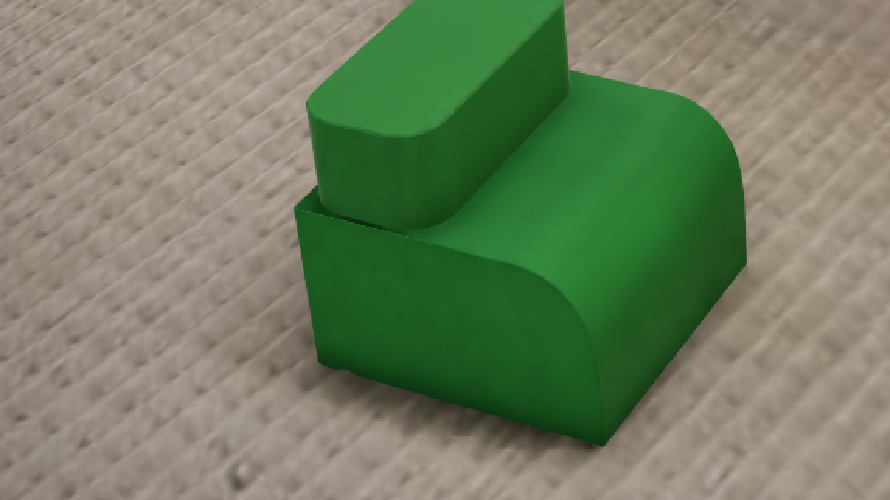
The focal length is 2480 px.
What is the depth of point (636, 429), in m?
0.46
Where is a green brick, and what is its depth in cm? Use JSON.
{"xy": [617, 218], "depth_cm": 45.4}
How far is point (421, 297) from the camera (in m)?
0.46
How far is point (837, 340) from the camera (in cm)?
47.4
